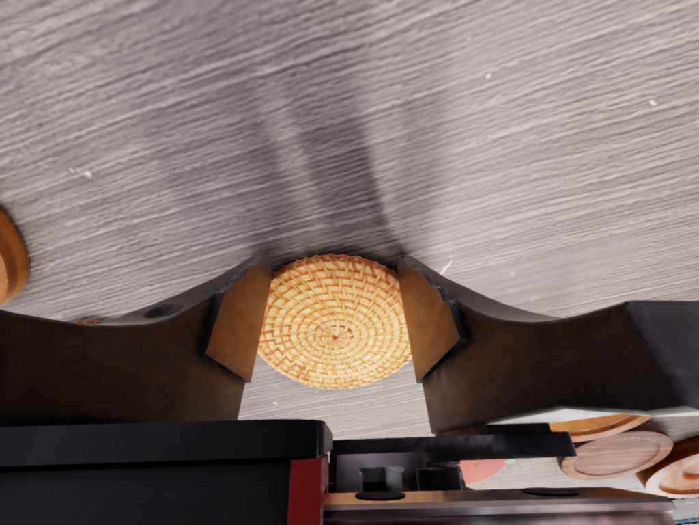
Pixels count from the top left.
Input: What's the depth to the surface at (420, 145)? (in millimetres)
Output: approx. 122 millimeters
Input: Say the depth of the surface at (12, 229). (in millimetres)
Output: approx. 139 millimeters
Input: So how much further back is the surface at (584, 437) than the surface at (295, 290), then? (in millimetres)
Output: approx. 71 millimeters
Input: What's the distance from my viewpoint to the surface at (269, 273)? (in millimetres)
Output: approx. 144 millimeters
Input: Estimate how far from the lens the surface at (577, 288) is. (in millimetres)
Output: approx. 164 millimeters
